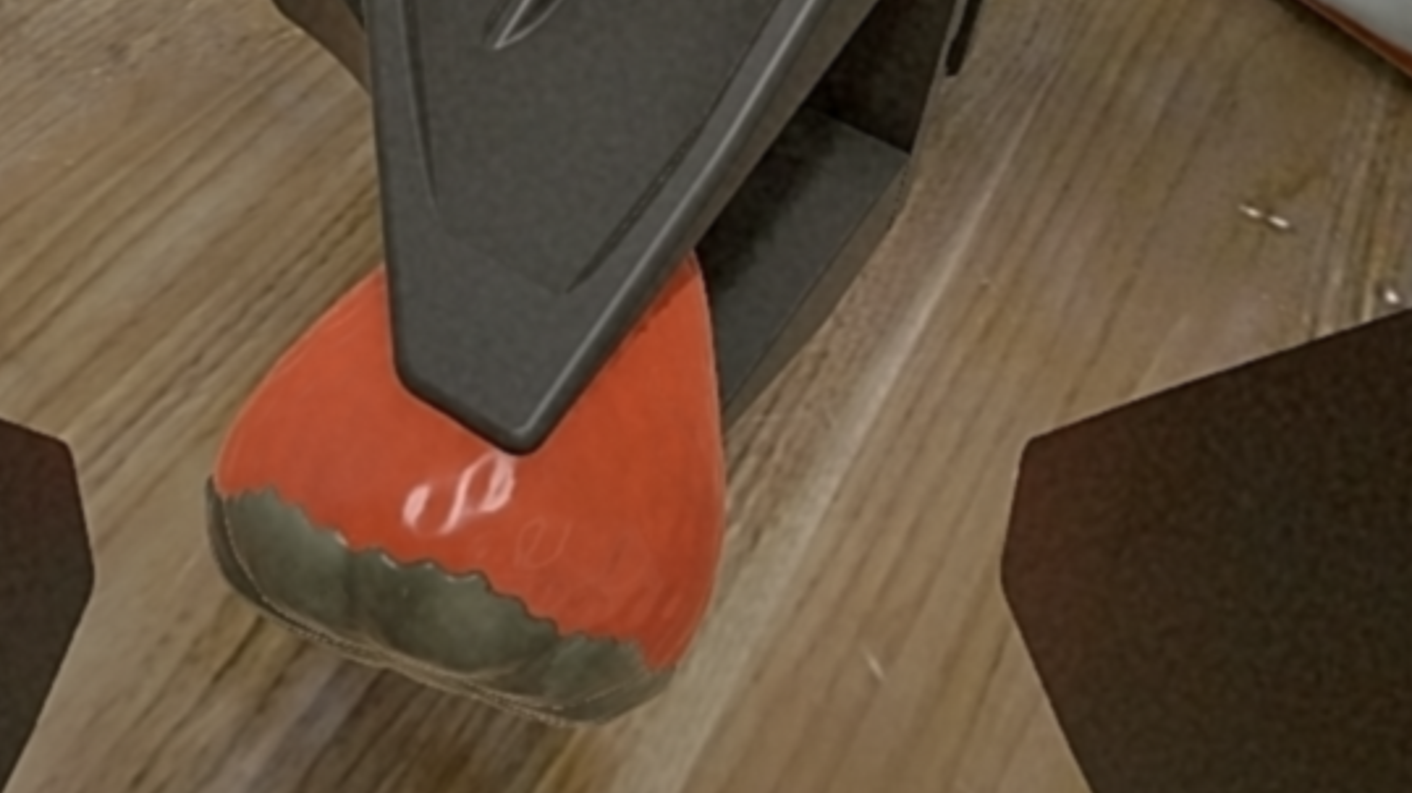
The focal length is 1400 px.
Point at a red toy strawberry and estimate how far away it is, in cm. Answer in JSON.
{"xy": [381, 485], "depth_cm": 10.0}
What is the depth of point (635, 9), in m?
0.12
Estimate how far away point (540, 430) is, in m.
0.10
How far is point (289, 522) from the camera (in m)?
0.10
